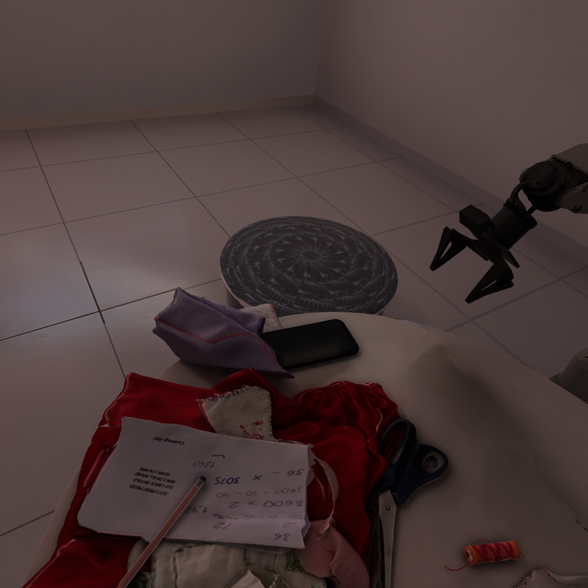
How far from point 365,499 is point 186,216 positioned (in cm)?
191.5

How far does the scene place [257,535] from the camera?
0.426m

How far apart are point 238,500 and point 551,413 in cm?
50.0

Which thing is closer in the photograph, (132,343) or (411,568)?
(411,568)

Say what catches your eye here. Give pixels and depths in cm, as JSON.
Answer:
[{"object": "lilac cloth", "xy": [187, 332], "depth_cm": 61.9}, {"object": "white paper sheet", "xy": [282, 474], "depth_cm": 47.9}, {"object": "orange pen", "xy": [126, 581], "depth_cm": 38.6}, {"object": "white fabric band", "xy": [330, 476], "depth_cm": 49.9}, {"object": "blue handled scissors", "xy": [384, 521], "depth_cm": 51.4}]

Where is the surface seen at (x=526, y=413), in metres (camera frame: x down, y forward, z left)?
(0.182, 0.666, -0.352)

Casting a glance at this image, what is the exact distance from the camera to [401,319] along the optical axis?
0.800 m

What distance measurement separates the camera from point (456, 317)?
1824 mm

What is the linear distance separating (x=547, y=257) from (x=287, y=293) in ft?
5.493

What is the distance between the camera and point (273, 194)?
2.483 metres

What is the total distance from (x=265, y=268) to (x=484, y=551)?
0.985 m

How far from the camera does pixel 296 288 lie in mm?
1291

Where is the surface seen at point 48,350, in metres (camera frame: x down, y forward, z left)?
(0.189, 1.475, 0.824)

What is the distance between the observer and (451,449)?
605mm

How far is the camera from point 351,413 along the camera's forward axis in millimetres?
615

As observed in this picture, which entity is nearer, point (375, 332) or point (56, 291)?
point (375, 332)

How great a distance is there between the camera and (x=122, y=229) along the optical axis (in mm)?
2061

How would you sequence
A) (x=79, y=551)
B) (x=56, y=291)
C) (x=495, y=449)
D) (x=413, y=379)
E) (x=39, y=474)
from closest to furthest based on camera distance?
(x=79, y=551)
(x=495, y=449)
(x=413, y=379)
(x=39, y=474)
(x=56, y=291)
